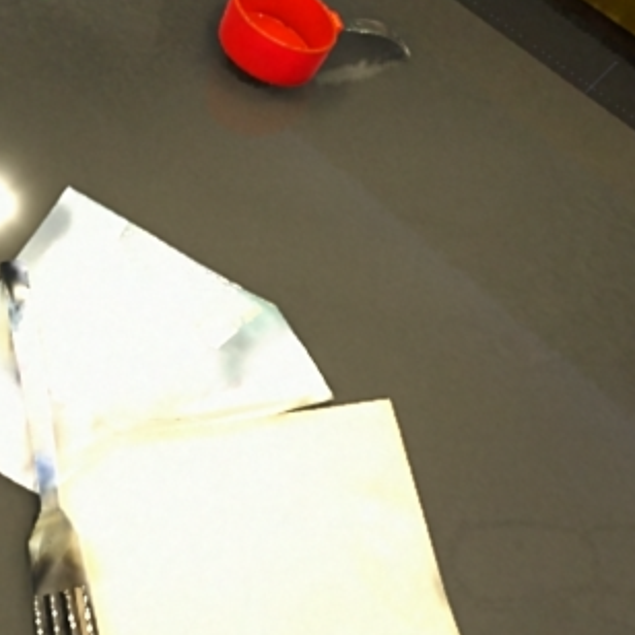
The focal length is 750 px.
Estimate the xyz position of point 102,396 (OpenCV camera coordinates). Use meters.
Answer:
(-0.107, 0.039, 0.357)

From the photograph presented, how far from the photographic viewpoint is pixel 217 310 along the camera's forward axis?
40.3 cm

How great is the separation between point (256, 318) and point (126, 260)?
7.7 cm

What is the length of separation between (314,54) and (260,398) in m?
0.23

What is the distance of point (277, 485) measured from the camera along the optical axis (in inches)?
14.65

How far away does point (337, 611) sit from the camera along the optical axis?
35.6cm

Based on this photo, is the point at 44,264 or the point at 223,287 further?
the point at 223,287

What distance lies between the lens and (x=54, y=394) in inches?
13.77

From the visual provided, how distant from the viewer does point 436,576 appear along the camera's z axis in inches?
14.95

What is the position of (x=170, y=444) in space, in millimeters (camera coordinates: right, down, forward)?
(-75, 61, 363)

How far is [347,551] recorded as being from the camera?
0.37 metres

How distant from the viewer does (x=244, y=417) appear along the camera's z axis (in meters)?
0.38

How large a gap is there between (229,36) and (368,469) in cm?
27.8

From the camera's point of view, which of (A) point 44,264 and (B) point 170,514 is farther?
(A) point 44,264

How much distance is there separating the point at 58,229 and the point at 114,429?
4.62 inches

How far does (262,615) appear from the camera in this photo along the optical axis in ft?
1.13

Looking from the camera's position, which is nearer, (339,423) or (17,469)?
(17,469)
